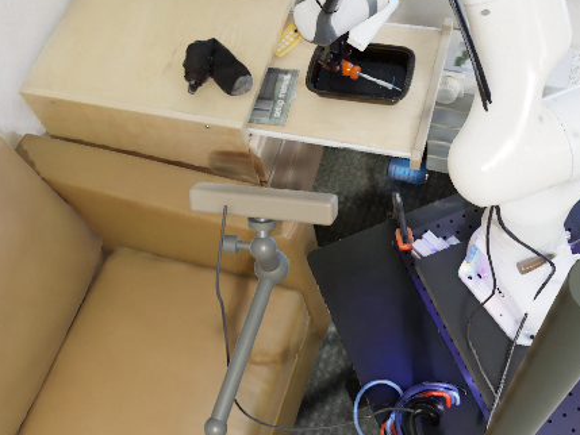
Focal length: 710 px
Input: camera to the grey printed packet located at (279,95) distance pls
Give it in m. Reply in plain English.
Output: About 1.57 m from the camera.
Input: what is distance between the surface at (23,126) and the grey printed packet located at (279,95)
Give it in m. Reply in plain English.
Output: Around 0.63 m.
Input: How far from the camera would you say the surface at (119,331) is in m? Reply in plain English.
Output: The depth is 1.64 m.
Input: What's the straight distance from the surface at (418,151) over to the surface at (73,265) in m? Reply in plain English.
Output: Somewhere around 0.83 m.
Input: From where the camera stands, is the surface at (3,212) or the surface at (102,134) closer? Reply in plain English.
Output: The surface at (3,212), I think.
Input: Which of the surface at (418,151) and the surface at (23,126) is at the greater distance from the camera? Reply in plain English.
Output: It would be the surface at (23,126).
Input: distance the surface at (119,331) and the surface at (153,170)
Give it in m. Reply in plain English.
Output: approx 0.39 m
